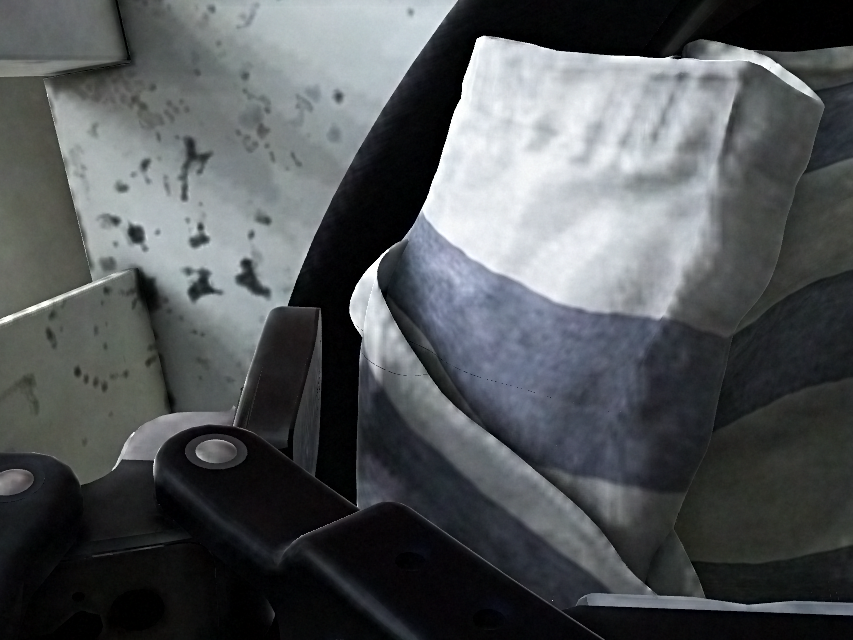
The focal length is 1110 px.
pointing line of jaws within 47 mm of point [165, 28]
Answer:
no
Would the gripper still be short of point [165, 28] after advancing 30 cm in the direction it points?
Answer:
no
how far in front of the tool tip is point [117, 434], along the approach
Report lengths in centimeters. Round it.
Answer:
Approximately 11 cm.
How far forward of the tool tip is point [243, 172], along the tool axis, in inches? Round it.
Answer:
It's 6 in.
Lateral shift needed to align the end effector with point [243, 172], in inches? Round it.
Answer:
Best guess: 3 in left.
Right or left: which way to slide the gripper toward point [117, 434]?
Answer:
Hmm, left.
